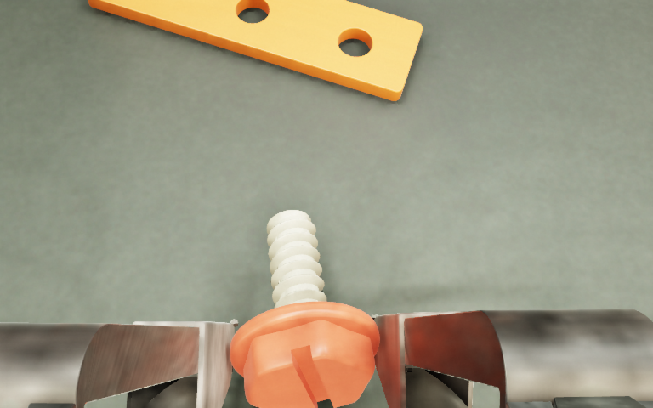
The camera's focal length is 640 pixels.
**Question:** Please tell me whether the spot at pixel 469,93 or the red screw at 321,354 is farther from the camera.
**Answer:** The spot at pixel 469,93

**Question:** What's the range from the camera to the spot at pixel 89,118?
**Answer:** Roughly 20.0 centimetres

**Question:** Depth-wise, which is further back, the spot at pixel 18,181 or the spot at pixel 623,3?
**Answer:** The spot at pixel 623,3

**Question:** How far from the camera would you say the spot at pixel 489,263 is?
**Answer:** Roughly 18.9 centimetres

